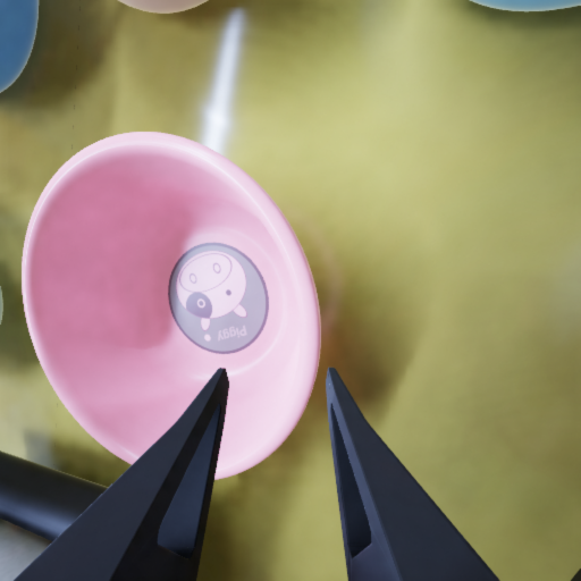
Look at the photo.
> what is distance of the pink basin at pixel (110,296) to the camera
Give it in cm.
Approximately 32.1 centimeters.
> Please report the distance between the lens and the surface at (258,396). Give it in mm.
Approximately 286 millimeters.
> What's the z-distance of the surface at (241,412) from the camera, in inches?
Approximately 10.9 inches.
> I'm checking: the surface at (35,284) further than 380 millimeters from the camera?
Nope.
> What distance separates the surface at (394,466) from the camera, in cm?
Approximately 6.6 centimeters.
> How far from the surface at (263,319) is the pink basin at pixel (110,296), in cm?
Approximately 21.0 centimeters.
